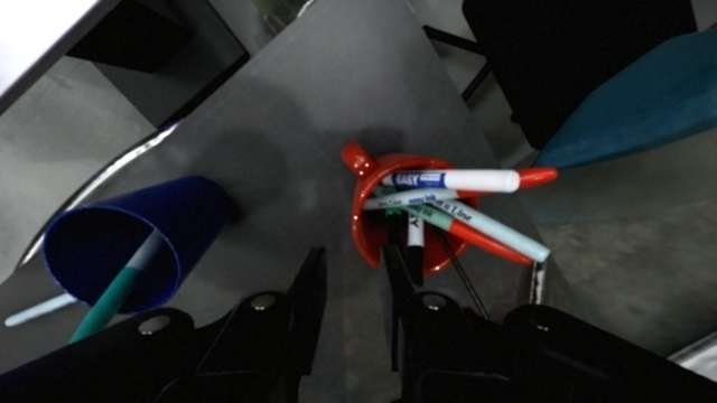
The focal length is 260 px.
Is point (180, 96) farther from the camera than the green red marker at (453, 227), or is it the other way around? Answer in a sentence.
Out of point (180, 96) and the green red marker at (453, 227), the one further from the camera is point (180, 96).
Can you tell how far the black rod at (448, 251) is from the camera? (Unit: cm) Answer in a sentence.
The camera sees the black rod at (448, 251) at a depth of 19.9 cm.
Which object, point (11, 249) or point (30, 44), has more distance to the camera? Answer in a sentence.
Between point (30, 44) and point (11, 249), the one that lies farther from the camera is point (11, 249).
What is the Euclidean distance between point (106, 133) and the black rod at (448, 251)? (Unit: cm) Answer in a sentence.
Measured point to point, point (106, 133) and the black rod at (448, 251) are 135.1 cm apart.
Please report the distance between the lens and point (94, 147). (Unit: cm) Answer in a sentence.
The camera is separated from point (94, 147) by 102.2 cm.
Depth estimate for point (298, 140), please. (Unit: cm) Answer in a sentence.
The distance between the lens and point (298, 140) is 24.1 cm.
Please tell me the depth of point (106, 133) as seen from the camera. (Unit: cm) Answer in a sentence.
Point (106, 133) sits 101.0 cm from the camera.
